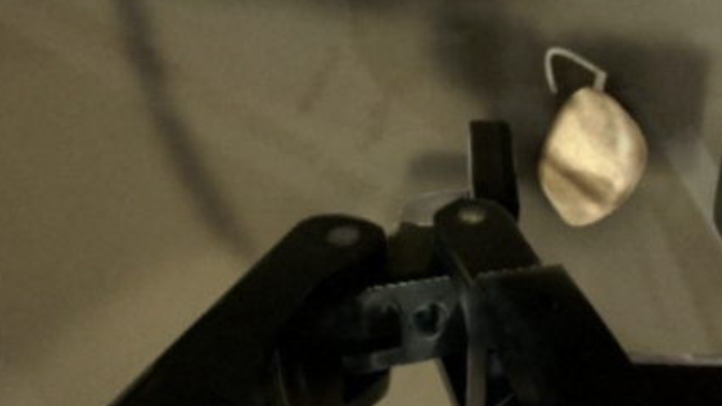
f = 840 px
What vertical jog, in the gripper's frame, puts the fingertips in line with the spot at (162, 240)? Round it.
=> 3 centimeters down
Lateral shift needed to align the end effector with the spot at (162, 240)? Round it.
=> 10 centimeters left
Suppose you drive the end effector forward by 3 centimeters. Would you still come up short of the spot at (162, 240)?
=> nope
